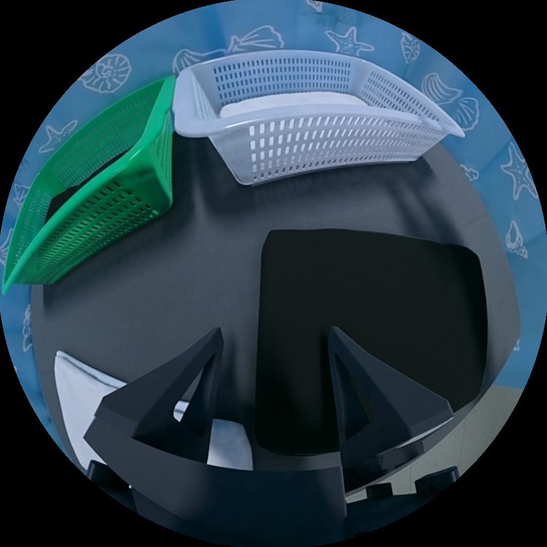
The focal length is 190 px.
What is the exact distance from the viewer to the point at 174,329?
0.157 metres

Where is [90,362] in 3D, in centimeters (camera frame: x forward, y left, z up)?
(14.3, 23.7, -11.5)

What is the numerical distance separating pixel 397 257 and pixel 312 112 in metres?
0.132

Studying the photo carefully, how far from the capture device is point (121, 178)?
0.098 metres

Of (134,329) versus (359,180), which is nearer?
(134,329)

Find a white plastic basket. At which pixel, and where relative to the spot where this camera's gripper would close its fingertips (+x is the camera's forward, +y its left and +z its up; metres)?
(195, 122), offset (-0.018, 0.051, 0.133)

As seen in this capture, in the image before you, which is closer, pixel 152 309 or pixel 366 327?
pixel 366 327

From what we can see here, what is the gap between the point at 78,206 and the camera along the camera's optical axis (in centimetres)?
9.0

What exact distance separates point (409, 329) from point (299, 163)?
184 millimetres

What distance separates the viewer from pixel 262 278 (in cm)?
14.4

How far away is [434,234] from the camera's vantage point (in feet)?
0.588

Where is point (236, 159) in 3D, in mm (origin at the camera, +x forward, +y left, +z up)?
(136, 30, 94)

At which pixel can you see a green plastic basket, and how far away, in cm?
[141,166], 10.5 cm

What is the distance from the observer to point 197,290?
167 millimetres

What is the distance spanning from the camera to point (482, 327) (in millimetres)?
117

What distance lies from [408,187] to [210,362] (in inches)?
11.62

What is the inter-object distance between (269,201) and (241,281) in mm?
89

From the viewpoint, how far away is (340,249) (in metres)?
0.142
